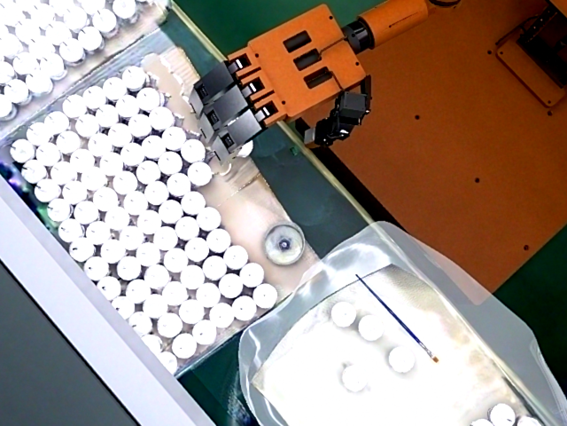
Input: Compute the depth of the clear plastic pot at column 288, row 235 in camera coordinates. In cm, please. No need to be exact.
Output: 108 cm
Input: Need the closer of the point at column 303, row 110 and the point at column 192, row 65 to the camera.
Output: The point at column 303, row 110
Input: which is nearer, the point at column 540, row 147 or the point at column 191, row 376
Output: The point at column 191, row 376
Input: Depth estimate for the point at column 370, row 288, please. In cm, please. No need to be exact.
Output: 107 cm
